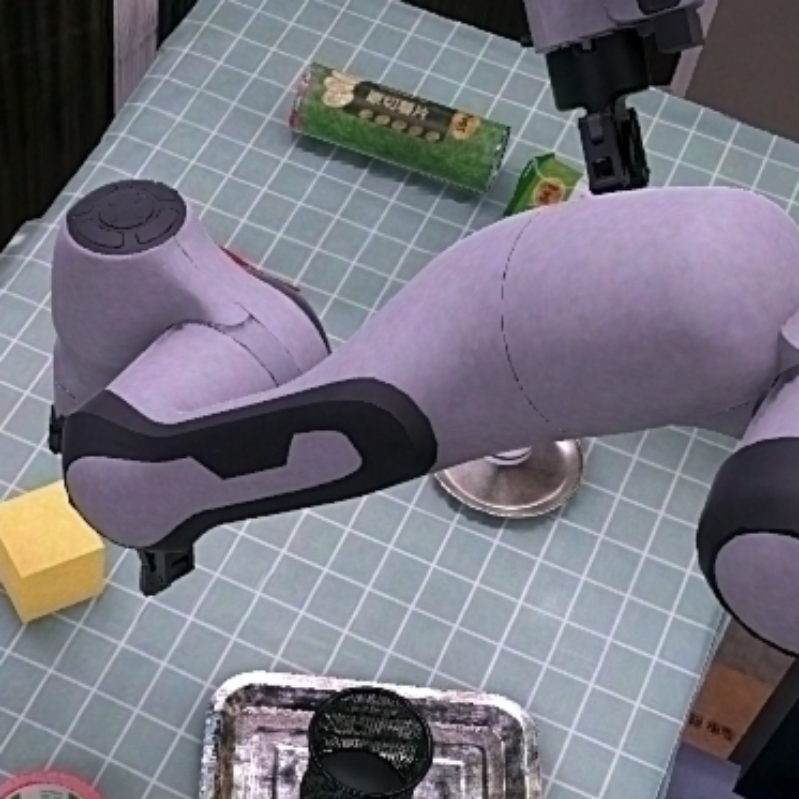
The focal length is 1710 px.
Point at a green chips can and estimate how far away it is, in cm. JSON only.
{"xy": [440, 140], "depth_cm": 164.0}
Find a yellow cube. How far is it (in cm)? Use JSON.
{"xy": [31, 566], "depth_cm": 133.4}
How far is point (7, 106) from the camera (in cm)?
196.1
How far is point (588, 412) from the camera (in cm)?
76.3
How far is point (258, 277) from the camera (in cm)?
100.2
